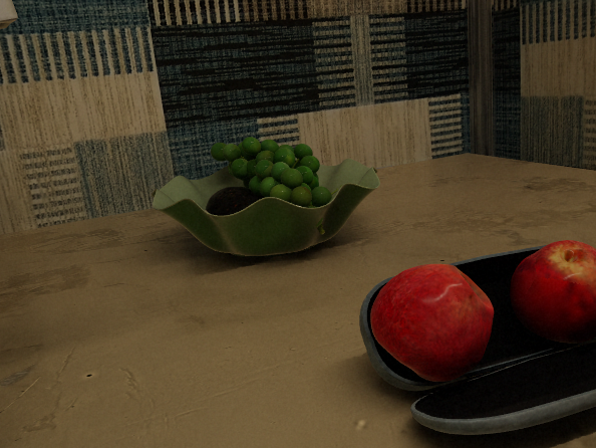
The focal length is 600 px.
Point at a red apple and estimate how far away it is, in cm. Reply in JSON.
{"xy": [451, 337], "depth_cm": 27.7}
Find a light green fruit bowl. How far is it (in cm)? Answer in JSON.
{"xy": [280, 219], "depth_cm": 51.4}
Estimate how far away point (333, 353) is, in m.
0.366
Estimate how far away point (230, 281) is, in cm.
50.8
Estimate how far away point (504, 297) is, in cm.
35.7
